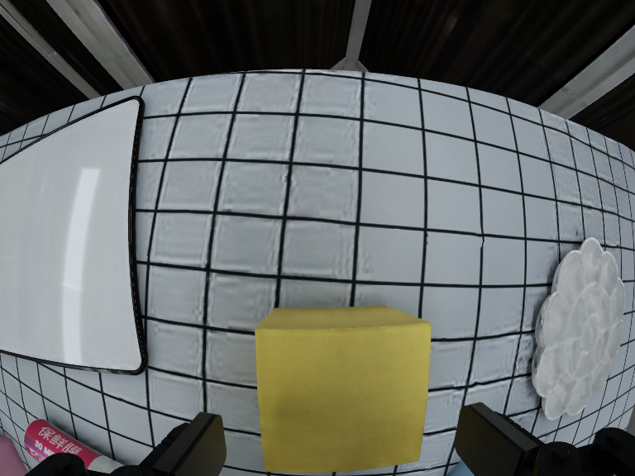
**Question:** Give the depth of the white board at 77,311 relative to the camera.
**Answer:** around 0.159 meters

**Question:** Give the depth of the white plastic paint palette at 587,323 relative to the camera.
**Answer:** around 0.170 meters

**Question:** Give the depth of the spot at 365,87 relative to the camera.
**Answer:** around 0.197 meters

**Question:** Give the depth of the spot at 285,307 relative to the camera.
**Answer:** around 0.173 meters

